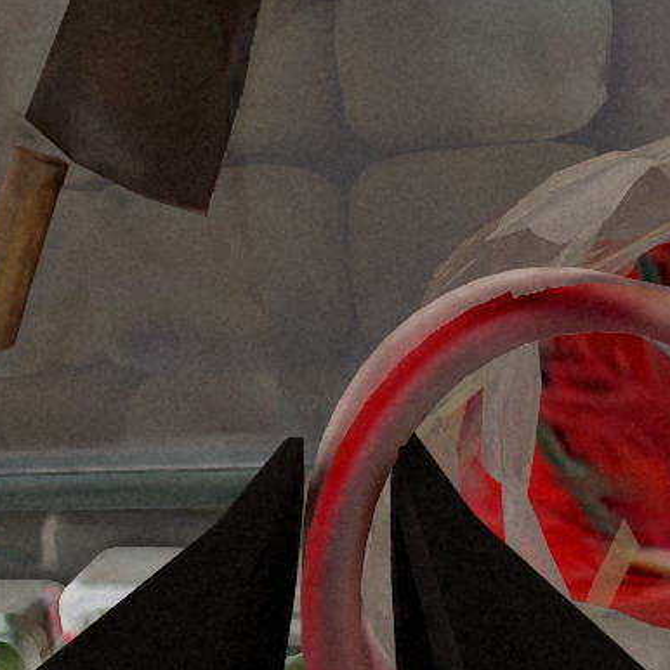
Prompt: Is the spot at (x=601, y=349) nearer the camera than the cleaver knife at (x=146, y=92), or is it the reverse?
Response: The spot at (x=601, y=349).

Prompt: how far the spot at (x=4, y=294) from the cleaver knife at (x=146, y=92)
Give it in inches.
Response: 5.3 inches.

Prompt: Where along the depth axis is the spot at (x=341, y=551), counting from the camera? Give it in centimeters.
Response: 9.7 centimeters.

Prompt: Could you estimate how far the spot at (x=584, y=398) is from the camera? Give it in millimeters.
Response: 199 millimeters.

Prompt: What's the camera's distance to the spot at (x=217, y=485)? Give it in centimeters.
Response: 36.4 centimeters.

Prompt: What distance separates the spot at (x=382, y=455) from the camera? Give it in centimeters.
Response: 9.9 centimeters.

